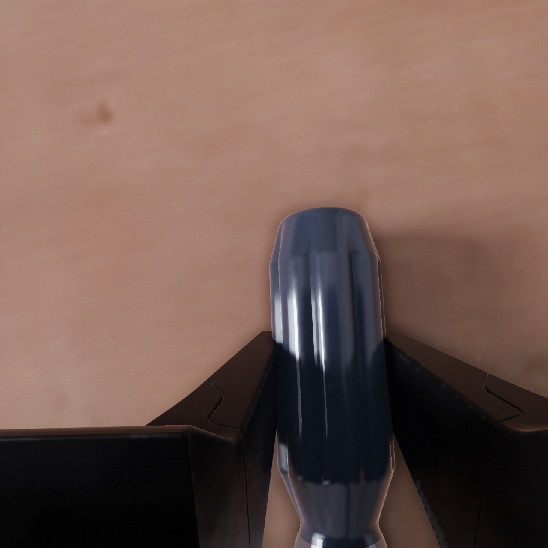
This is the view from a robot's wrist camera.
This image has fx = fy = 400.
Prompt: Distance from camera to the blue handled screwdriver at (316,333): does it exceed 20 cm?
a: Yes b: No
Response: b

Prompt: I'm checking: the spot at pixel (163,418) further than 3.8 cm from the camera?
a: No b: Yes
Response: b

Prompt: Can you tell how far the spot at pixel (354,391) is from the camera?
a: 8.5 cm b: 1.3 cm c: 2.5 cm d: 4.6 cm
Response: a

